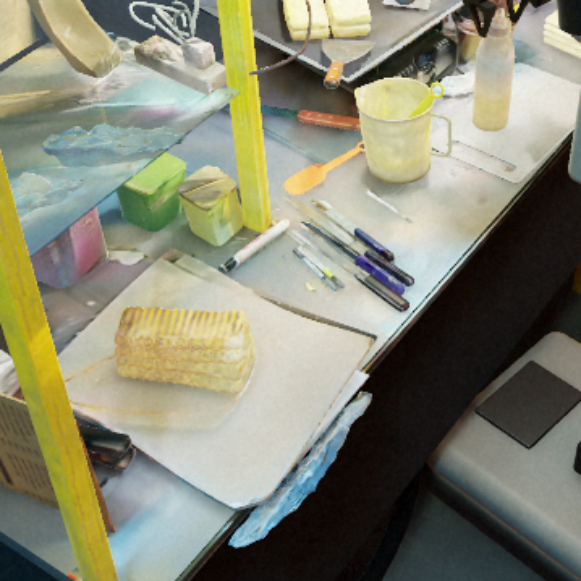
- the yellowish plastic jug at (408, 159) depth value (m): 1.91
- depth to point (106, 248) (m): 1.85
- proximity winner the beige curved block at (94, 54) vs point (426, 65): beige curved block at (94, 54)
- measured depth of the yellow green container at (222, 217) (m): 1.84
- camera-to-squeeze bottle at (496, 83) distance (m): 1.96
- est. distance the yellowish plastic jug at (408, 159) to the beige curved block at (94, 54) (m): 0.55
